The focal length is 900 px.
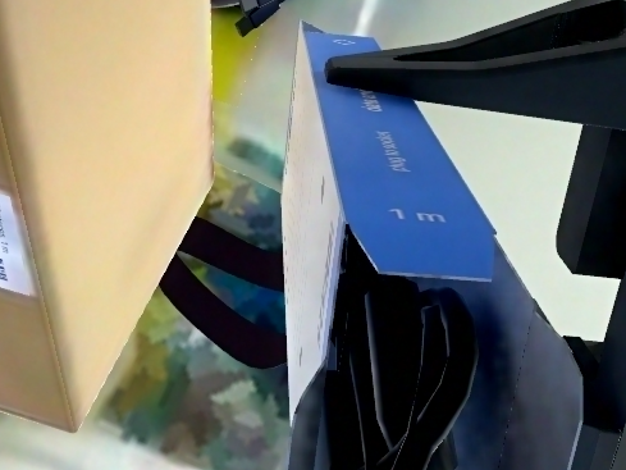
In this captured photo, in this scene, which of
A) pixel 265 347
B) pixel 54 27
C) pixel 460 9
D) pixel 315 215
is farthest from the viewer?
pixel 460 9

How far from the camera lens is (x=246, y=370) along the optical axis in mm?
761

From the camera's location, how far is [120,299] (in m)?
0.470

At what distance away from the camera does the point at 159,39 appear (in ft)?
1.420

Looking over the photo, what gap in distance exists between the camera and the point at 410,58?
208 mm

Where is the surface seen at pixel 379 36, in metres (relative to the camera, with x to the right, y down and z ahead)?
(0.067, -0.201, 0.909)

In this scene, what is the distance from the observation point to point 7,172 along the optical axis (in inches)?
12.85

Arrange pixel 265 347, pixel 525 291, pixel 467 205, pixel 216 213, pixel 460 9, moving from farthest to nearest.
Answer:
1. pixel 460 9
2. pixel 216 213
3. pixel 265 347
4. pixel 467 205
5. pixel 525 291

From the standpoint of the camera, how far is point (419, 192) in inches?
5.31

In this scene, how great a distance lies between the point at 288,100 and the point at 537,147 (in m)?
0.244

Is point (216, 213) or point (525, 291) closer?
point (525, 291)

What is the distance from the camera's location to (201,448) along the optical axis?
2.392 ft

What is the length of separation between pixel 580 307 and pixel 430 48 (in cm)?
63.5

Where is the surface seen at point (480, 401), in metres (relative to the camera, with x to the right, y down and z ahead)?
(0.023, 0.023, 0.122)

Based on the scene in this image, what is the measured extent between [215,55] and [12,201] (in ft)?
1.965

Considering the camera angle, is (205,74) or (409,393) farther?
(205,74)

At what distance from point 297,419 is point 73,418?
1.167 feet

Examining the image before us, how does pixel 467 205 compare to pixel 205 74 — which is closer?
pixel 467 205

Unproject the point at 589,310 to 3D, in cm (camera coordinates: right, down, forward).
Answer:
(24.5, 6.7, 80.1)

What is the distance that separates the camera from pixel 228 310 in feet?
2.368

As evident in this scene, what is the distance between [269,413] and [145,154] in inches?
14.10

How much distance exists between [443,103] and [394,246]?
0.084 metres

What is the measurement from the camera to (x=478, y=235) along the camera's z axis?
0.396 ft
